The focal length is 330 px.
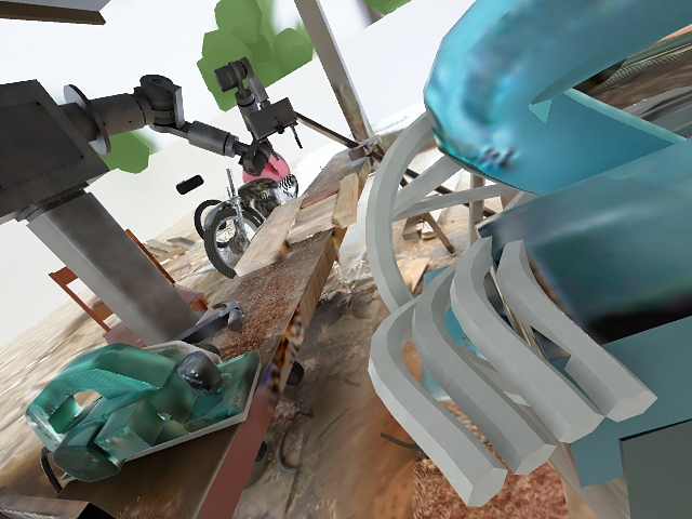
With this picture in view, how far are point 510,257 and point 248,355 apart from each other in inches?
17.80

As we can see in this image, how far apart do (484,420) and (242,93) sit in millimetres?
1289

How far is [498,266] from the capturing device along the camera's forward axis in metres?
0.103

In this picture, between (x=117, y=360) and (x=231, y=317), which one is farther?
(x=231, y=317)

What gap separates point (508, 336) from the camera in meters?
0.076

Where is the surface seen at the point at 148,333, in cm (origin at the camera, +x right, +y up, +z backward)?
(-67.5, -25.4, -111.6)

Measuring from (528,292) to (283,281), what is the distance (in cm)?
66.9

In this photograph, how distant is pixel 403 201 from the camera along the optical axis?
172 mm

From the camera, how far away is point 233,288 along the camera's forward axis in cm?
83.5

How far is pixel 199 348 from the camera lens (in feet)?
1.665

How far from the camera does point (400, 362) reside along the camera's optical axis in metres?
0.087

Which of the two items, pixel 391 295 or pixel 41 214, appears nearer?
pixel 391 295

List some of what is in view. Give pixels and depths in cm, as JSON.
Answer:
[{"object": "green electric planer", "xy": [125, 376], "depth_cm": 41.1}]

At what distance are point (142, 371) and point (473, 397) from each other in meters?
0.475

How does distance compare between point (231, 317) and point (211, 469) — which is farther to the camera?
point (231, 317)

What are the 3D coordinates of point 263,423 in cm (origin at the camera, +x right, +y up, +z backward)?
(-11.5, -22.7, -45.3)

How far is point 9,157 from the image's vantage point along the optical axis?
33.32 inches

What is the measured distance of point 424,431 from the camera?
0.223 feet
